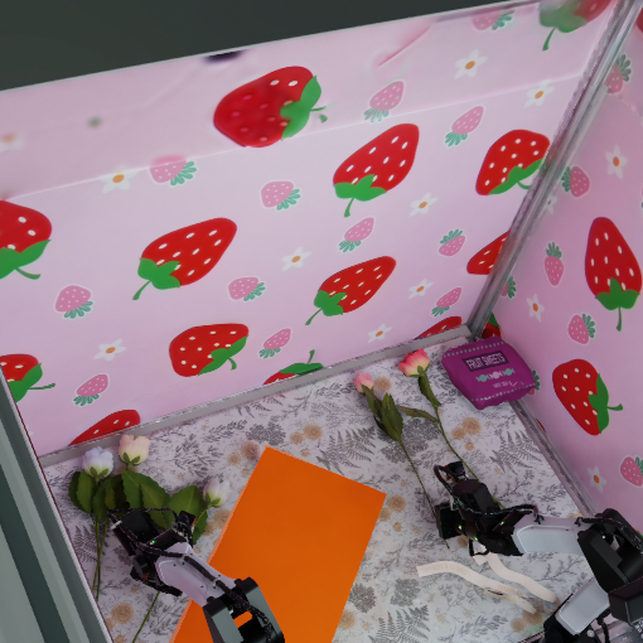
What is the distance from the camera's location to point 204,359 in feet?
7.381

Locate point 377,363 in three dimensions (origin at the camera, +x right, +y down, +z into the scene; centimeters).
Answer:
(12.9, 9.7, 251.2)

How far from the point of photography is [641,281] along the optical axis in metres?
2.104

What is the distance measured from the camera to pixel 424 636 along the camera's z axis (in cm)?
212.8

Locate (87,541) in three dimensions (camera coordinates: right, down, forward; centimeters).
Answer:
(-45.6, 42.8, 212.2)

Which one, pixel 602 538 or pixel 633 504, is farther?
pixel 633 504

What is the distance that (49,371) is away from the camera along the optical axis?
2.026 m

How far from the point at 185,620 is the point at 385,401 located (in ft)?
2.131

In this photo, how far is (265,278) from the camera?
2.119m

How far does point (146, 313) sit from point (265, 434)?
0.454 metres

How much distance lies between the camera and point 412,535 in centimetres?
225.9

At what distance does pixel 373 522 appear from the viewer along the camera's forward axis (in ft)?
7.410

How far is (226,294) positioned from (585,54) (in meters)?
0.798

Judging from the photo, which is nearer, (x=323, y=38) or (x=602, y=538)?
(x=323, y=38)

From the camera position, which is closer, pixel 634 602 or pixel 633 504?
pixel 634 602

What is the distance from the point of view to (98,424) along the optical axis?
2.251 meters

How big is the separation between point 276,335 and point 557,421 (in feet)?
2.229
